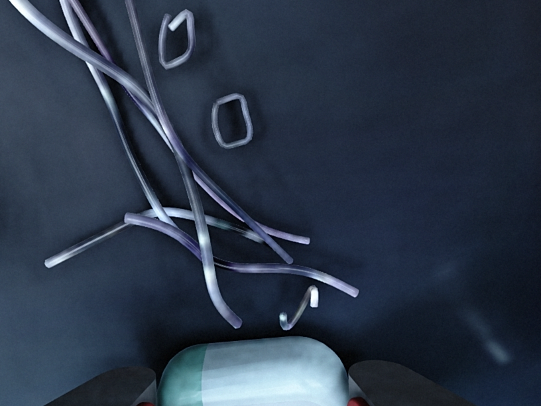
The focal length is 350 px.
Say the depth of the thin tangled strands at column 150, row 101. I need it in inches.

3 inches.

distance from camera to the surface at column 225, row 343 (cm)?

11 centimeters.

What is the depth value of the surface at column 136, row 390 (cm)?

10 centimeters.

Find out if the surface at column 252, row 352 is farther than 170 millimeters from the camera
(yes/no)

No.

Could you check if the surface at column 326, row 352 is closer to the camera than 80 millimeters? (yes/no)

No.

